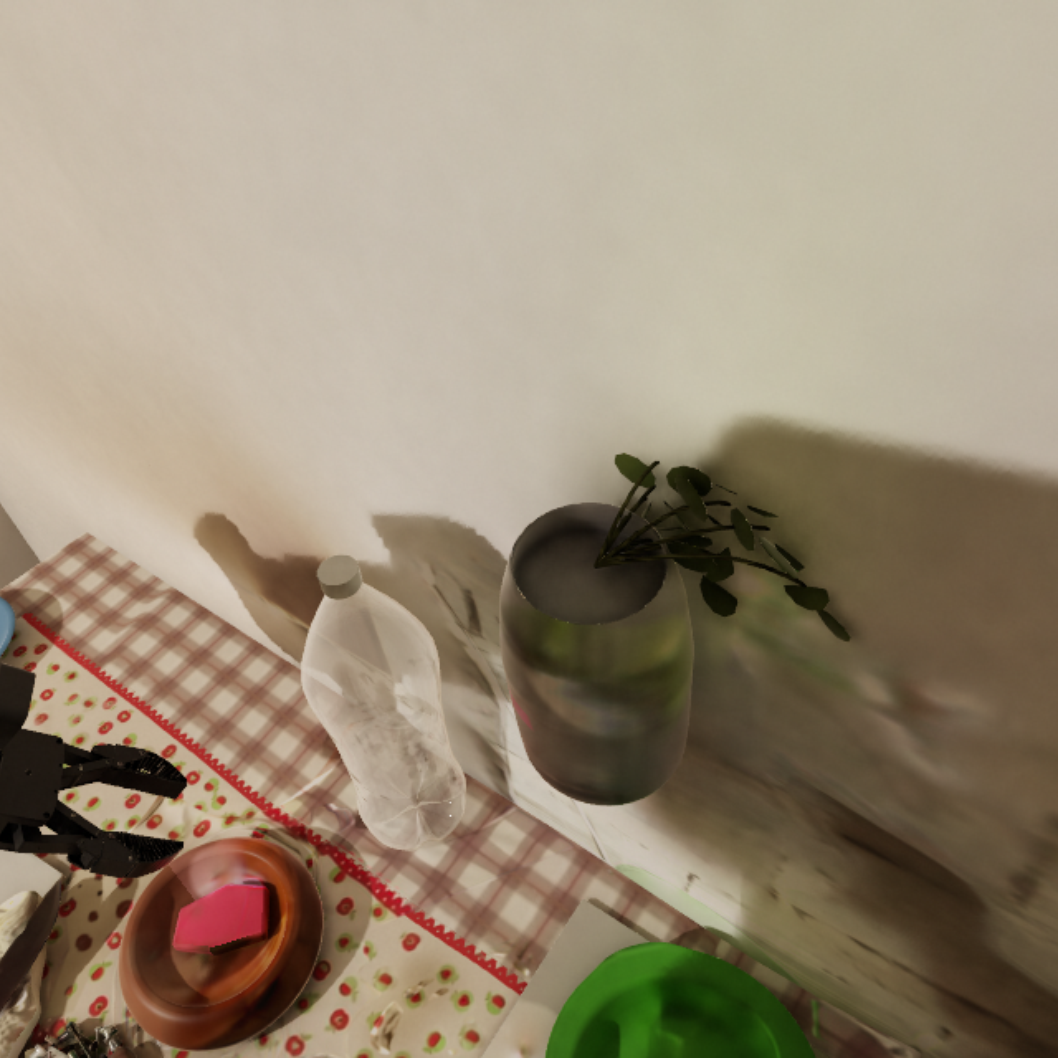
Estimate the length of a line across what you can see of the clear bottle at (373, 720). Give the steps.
Real size ≈ 9.5 cm
Edge pixels: (330, 736), (441, 697)
Apparent size = √((441 - 330)² + (736 - 697)²) = 118 px
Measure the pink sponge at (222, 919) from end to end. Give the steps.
Real size ≈ 8.5 cm
Edge pixels: (178, 916), (267, 922)
Apparent size = √((267 - 178)² + (922 - 916)²) = 89 px
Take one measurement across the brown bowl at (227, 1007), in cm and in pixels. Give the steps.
Real size ≈ 17.7 cm
Edge pixels: (153, 877), (285, 1009)
Apparent size = √((285 - 153)² + (1009 - 877)²) = 187 px
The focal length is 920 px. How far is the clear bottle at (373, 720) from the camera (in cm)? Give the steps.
Distance = focal length × real size / apparent size = 920 × 9.5 / 118 = 74.1 cm
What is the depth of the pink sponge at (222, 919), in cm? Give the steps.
Distance = focal length × real size / apparent size = 920 × 8.5 / 89 = 87.9 cm
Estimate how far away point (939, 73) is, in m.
0.279
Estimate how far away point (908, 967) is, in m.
0.671
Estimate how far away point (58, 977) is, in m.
0.853
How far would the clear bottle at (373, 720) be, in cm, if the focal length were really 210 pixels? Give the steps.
Distance = focal length × real size / apparent size = 210 × 9.5 / 118 = 16.9 cm
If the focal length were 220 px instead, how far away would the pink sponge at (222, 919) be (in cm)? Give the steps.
Distance = focal length × real size / apparent size = 220 × 8.5 / 89 = 21.0 cm
